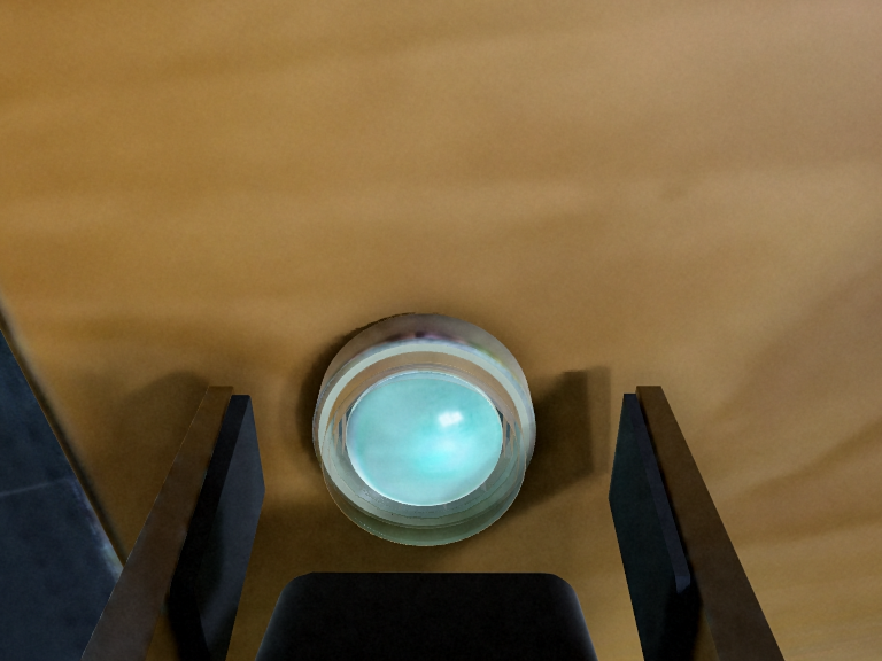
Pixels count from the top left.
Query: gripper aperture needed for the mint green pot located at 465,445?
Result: 3.4 centimeters
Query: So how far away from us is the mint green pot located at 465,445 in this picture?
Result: 14.6 centimeters
